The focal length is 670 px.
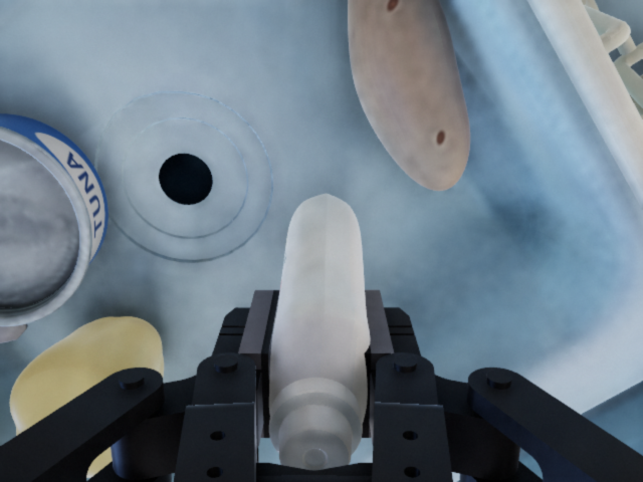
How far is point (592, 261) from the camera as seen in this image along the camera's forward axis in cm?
19.5

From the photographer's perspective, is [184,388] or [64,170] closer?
[184,388]

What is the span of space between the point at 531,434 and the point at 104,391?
81 mm

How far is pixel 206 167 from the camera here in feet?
0.82

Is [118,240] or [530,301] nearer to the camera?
[530,301]

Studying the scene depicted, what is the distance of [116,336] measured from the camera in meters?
0.21

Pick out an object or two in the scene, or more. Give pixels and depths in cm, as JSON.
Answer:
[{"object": "white bottle", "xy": [308, 345], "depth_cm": 14.2}, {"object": "brown potato", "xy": [422, 55], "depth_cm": 17.8}]

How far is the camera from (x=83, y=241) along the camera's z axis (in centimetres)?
20.6

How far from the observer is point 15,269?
0.22 meters

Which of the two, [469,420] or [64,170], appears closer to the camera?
[469,420]

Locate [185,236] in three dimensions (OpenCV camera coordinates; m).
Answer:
(-0.048, -0.002, 0.236)

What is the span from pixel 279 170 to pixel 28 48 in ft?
0.29

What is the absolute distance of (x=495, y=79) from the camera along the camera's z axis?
186 millimetres

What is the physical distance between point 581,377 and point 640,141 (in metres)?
0.07

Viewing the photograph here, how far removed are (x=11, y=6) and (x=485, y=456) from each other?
186mm

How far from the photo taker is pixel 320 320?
14.3 centimetres

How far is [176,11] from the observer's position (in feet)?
0.68

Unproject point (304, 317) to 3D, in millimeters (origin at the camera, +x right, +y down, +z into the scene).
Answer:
(-4, 16, 144)
